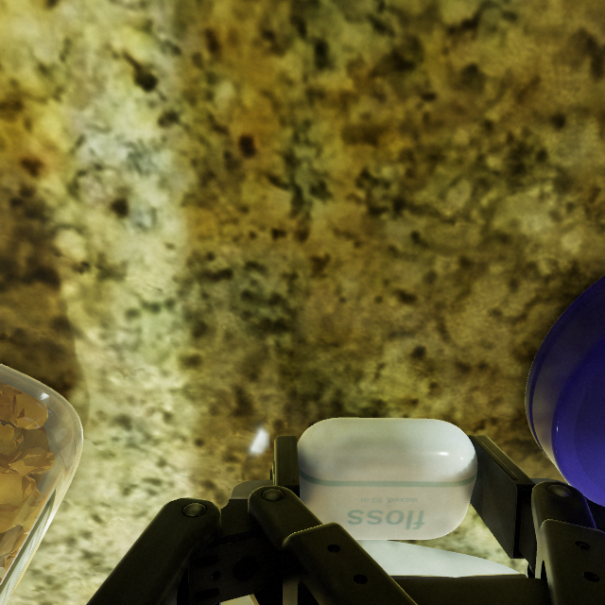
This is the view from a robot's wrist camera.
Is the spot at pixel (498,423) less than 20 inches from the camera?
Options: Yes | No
Yes
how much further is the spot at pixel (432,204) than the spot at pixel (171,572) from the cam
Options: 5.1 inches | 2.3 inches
2.3 inches
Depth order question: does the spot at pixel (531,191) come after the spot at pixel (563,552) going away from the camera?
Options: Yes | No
Yes
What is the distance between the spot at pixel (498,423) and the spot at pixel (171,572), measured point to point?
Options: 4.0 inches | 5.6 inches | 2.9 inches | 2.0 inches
5.6 inches
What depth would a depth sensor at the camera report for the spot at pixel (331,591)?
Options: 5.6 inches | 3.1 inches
3.1 inches
